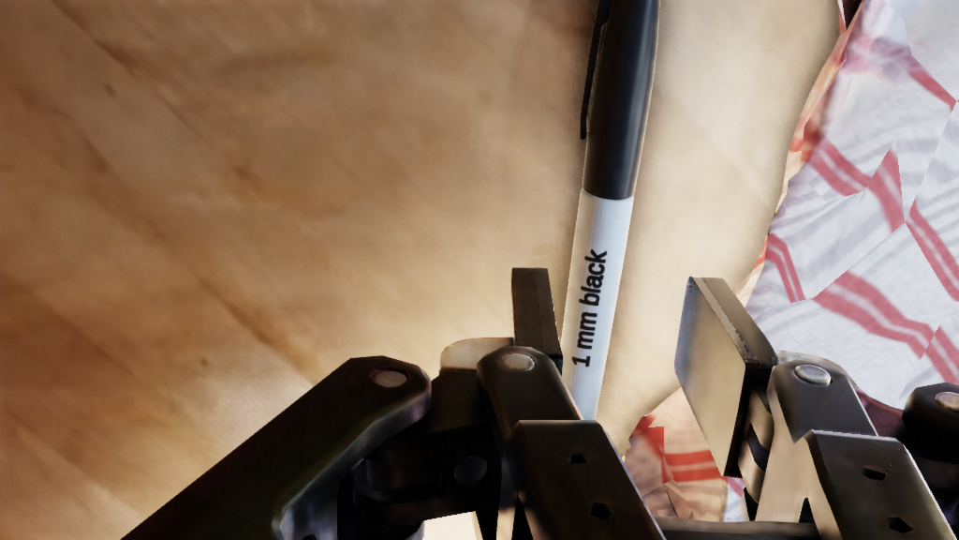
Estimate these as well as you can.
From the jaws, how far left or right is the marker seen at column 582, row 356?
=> 0.1 cm left.
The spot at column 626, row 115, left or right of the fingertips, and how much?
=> 0.5 cm right.
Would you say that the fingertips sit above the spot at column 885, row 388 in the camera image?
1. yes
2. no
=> 1.
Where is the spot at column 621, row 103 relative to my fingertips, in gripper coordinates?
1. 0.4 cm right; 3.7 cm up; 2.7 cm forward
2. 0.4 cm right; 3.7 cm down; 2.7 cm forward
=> 1.
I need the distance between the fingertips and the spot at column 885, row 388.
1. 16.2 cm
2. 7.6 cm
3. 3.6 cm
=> 2.
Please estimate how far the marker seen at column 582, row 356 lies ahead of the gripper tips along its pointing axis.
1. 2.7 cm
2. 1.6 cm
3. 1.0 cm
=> 1.
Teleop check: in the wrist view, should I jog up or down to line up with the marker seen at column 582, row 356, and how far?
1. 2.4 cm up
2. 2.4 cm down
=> 2.
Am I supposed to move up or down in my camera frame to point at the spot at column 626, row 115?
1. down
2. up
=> 2.
